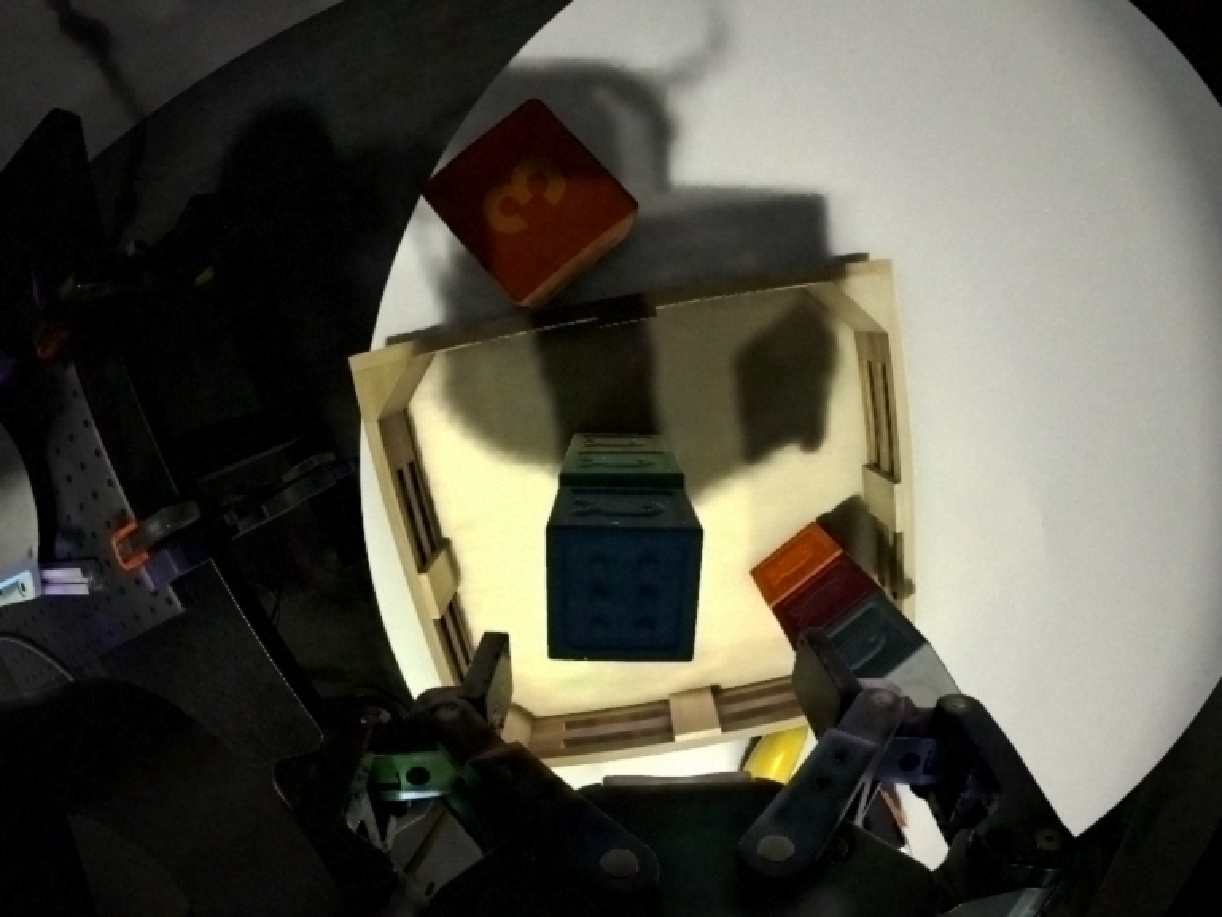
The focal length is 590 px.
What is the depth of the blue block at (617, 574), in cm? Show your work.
Physical size ≈ 5.4 cm
Endpoints: (545, 573), (699, 576)
Size in the image = √((699 − 545)² + (576 − 573)²) = 154 px
Depth = focal length × physical size ÷ size in the image = 590 × 5.4 ÷ 154 = 20.7 cm
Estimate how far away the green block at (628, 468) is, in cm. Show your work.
Physical size ≈ 5.3 cm
Endpoints: (561, 467), (682, 470)
Size in the image = √((682 − 561)² + (470 − 467)²) = 121 px
Depth = focal length × physical size ÷ size in the image = 590 × 5.3 ÷ 121 = 25.8 cm
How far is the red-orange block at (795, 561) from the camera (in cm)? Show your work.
Physical size ≈ 5.3 cm
Endpoints: (760, 592), (827, 534)
Size in the image = √((827 − 760)² + (592 − 534)²) = 89 px
Depth = focal length × physical size ÷ size in the image = 590 × 5.3 ÷ 89 = 35.1 cm
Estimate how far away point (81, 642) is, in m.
0.36
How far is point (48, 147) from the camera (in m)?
0.28
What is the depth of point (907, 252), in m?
0.33
